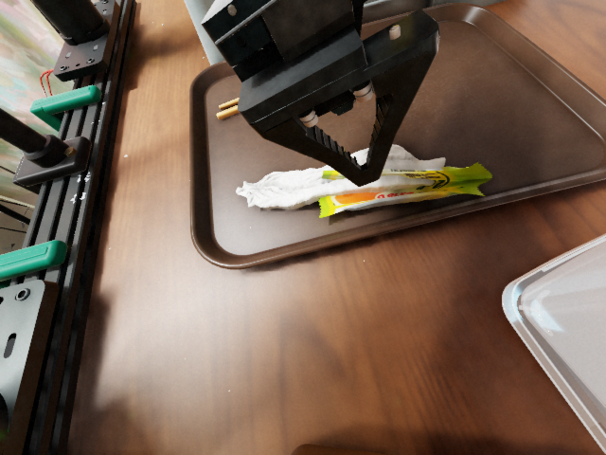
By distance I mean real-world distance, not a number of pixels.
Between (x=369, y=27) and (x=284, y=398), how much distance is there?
0.44 m

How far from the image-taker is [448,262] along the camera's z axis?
18.4cm

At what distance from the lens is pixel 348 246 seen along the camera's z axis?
7.83 inches

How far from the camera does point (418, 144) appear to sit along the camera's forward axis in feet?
0.76

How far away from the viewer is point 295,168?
9.29 inches

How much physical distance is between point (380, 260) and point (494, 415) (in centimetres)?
11.9

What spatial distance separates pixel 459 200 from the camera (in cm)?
20.1

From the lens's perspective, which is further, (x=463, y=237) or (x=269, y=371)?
(x=463, y=237)

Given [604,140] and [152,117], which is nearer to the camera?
[604,140]

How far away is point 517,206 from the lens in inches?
7.77

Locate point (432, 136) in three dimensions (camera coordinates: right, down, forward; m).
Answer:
(0.137, -0.097, 0.235)

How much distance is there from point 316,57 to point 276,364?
0.19 m

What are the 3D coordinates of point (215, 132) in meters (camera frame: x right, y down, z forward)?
(-0.107, -0.116, 0.272)

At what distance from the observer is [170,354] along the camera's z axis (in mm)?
178

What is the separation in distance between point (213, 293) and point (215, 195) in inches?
3.89

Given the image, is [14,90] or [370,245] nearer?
[370,245]

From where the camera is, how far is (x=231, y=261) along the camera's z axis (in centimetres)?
18.8
